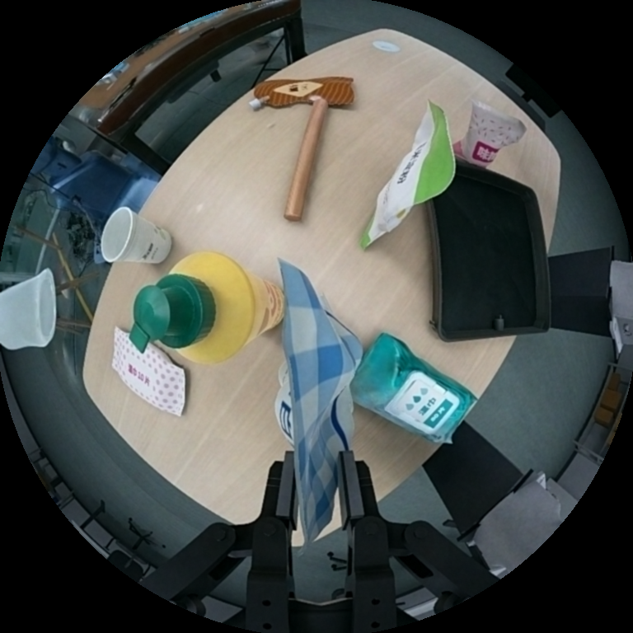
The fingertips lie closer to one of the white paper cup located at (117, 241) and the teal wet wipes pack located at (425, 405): the teal wet wipes pack.
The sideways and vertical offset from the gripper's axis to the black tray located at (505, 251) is 32.8 cm right and 12.2 cm up.
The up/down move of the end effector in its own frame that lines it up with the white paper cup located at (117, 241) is 13.8 cm up.
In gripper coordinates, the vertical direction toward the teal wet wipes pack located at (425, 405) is down.
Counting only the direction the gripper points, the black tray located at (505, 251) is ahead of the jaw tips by 23.3 cm.
